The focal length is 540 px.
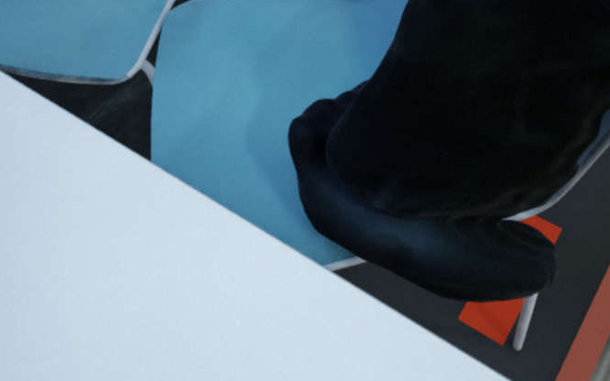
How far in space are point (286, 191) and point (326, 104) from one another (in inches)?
6.10

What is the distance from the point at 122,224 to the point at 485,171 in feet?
0.833

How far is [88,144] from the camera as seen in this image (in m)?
0.393

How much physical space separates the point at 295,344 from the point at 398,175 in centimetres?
14.4

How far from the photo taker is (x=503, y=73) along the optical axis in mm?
337

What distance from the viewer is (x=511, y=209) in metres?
0.458

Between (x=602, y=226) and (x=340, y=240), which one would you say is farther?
(x=602, y=226)

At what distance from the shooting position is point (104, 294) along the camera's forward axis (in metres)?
0.339

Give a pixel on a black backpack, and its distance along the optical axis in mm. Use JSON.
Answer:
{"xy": [493, 57], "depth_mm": 320}

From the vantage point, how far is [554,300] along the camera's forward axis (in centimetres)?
100.5

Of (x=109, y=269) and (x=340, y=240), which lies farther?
(x=340, y=240)

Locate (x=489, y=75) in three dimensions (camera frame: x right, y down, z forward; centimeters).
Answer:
(11.7, -7.3, 33.9)

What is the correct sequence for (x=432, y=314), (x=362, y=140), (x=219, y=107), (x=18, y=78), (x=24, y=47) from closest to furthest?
1. (x=362, y=140)
2. (x=219, y=107)
3. (x=24, y=47)
4. (x=432, y=314)
5. (x=18, y=78)

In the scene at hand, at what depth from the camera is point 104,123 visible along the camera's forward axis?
1316 millimetres

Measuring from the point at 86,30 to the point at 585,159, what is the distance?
700 millimetres

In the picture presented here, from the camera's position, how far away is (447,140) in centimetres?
38.4

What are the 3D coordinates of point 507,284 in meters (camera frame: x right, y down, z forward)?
(0.167, 0.078, 0.443)

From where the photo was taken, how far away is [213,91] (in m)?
0.735
